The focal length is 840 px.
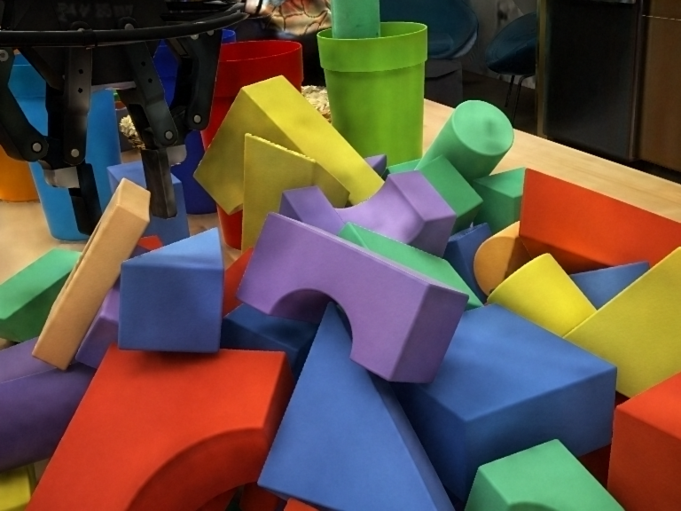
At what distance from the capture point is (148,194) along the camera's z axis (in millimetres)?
404

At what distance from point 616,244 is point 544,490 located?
16.2cm

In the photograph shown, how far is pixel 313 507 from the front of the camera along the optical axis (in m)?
0.287

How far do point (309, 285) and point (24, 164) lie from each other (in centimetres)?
57.1

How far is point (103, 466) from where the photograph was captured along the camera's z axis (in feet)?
0.965

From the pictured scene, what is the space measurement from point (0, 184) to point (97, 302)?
0.517 m

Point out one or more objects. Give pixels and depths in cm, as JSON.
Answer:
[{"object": "natural wood coloured block", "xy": [76, 321], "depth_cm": 34.9}, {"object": "blue block", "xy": [152, 298], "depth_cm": 31.0}, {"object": "purple arch block", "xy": [377, 300], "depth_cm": 29.3}]

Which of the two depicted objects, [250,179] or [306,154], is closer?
[250,179]

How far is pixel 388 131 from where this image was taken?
659 mm

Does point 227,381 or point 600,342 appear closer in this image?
point 227,381

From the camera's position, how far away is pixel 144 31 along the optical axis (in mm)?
332

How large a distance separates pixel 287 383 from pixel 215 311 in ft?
0.130

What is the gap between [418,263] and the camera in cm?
37.4

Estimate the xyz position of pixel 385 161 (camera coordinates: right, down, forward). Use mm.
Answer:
(28, -60, 527)

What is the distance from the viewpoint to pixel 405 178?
40.3cm

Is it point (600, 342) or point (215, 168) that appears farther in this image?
point (215, 168)

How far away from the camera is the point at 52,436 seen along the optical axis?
0.341 metres

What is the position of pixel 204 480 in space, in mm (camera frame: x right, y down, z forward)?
(-50, 83, 310)
